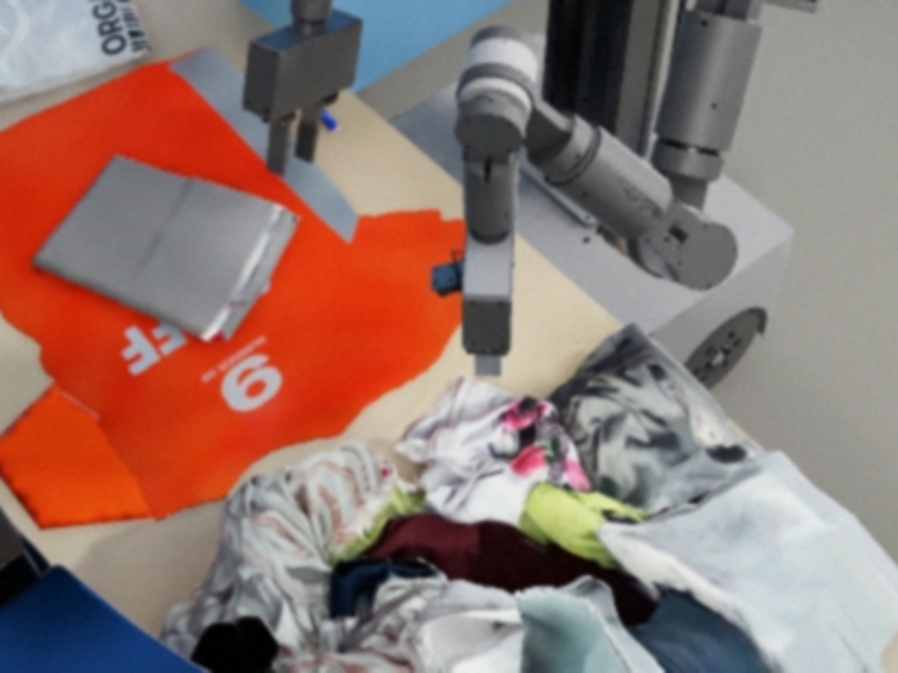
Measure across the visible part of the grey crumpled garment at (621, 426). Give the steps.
True size ≈ 14.4 cm
Endpoints: (577, 460), (691, 375)
Apparent size = sqrt((691 - 577)^2 + (460 - 375)^2) = 142 px
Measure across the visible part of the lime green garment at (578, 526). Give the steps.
True size ≈ 5.3 cm
Endpoints: (571, 548), (589, 495)
Apparent size = sqrt((589 - 571)^2 + (548 - 495)^2) = 56 px
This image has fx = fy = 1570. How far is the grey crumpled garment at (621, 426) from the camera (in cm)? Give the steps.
Depth = focal length * true size / apparent size = 1570 * 14.4 / 142 = 159.2 cm
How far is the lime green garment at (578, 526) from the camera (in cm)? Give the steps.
Depth = focal length * true size / apparent size = 1570 * 5.3 / 56 = 148.6 cm
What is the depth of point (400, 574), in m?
1.434
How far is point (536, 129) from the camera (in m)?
1.344
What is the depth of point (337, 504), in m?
1.473
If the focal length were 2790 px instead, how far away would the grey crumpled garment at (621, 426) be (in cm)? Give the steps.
Depth = focal length * true size / apparent size = 2790 * 14.4 / 142 = 282.9 cm
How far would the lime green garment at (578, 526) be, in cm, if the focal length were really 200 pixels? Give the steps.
Depth = focal length * true size / apparent size = 200 * 5.3 / 56 = 18.9 cm
